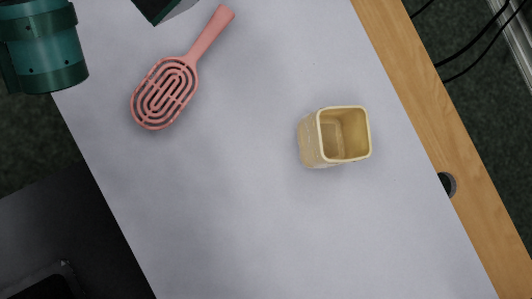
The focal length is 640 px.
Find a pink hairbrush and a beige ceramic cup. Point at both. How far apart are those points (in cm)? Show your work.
Pink hairbrush: at (206, 37), depth ≈ 97.4 cm
Beige ceramic cup: at (333, 140), depth ≈ 103.2 cm
Gap in the image plane ≈ 25.3 cm
Depth gap = 103.2 − 97.4 = 5.8 cm
Distance = √(gap in the image plane² + depth gap²) = √(25.3² + 5.8²) = 26.0 cm
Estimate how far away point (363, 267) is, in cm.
103.0
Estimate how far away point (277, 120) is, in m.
1.020
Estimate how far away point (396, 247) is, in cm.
104.7
